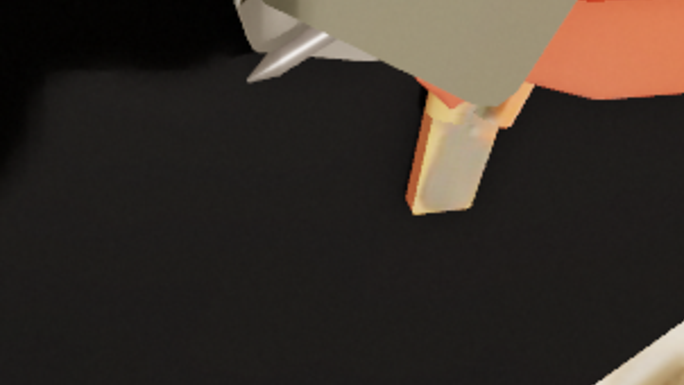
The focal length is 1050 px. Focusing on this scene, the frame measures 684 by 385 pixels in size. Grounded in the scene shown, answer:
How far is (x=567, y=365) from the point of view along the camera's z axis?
0.423 meters

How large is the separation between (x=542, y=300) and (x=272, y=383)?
4.16 inches

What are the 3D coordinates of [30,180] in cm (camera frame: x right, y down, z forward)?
(-10.1, -0.4, 33.6)

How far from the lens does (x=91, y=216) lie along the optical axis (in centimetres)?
34.7

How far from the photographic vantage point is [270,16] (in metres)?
0.302

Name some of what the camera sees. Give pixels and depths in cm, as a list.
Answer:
- orange handled pliers (671, 57): 32.8 cm

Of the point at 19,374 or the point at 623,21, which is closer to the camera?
the point at 623,21

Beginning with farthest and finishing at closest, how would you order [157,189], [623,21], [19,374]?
[19,374] > [157,189] > [623,21]

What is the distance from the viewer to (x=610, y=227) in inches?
15.33

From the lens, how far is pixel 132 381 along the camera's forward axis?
0.389 meters

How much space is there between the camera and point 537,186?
1.227 ft

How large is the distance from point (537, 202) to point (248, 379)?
12.5 centimetres

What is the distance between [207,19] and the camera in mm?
318

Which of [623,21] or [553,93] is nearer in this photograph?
[623,21]

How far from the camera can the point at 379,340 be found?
0.399 m

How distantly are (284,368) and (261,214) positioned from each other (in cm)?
7.1

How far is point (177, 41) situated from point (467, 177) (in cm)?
10.5

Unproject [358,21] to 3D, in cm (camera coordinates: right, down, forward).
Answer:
(0.4, -4.3, 26.4)
